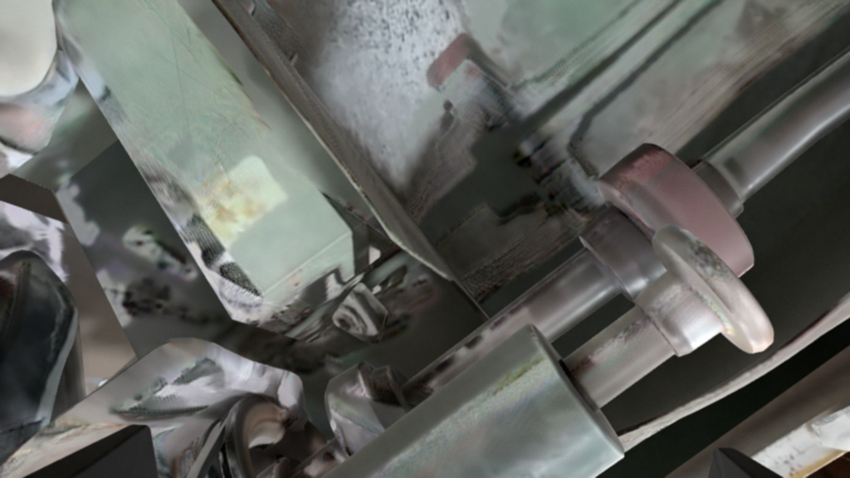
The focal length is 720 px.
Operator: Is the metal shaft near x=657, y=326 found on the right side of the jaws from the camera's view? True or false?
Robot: true
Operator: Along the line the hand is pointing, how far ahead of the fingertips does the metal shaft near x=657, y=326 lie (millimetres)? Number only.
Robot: 104
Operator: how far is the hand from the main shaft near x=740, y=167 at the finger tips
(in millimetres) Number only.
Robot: 324
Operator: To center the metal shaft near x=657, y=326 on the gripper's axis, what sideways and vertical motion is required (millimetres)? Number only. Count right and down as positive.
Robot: 68, 33
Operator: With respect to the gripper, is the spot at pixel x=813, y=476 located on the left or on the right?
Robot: right
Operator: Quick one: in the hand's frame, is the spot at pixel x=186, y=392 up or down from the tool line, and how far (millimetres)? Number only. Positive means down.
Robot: 162
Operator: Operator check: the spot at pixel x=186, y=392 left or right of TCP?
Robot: left
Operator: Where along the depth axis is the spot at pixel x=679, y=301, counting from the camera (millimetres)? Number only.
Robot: 221
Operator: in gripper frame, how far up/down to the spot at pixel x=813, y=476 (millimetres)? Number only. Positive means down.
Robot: 208
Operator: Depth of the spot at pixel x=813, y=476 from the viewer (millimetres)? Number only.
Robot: 409
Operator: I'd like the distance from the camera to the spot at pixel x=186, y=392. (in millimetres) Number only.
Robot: 406
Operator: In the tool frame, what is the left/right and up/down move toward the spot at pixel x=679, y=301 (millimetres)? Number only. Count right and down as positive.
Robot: 74, 26
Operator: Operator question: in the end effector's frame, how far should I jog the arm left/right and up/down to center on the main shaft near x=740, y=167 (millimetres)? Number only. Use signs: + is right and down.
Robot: 158, 38
